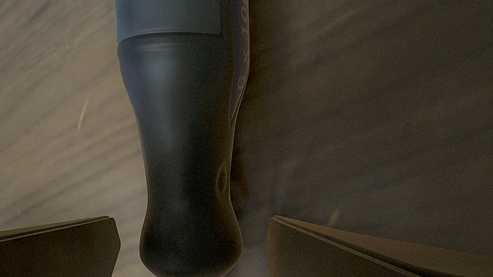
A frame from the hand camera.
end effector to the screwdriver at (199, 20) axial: 1 centimetre
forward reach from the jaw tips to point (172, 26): 1 centimetre
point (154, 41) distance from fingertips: 5 centimetres
